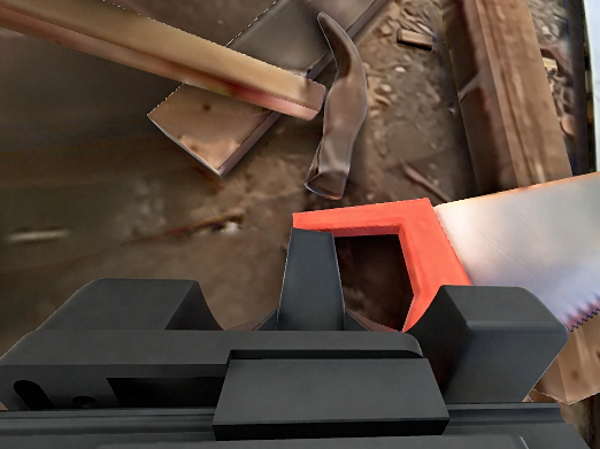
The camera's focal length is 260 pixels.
**Camera distance of the brown beam at [530, 152]?**
18 centimeters.

**Estimate how far the brown beam at [530, 152] lies from the point at [304, 216] in the physical scene.**
18 centimeters.

**Check whether the point at [83, 273] lies at a greater depth than the hammer at [66, 17].**
Yes.

**Distance between the point at [521, 107] and the hammer at [66, 17] please**
29 centimeters.

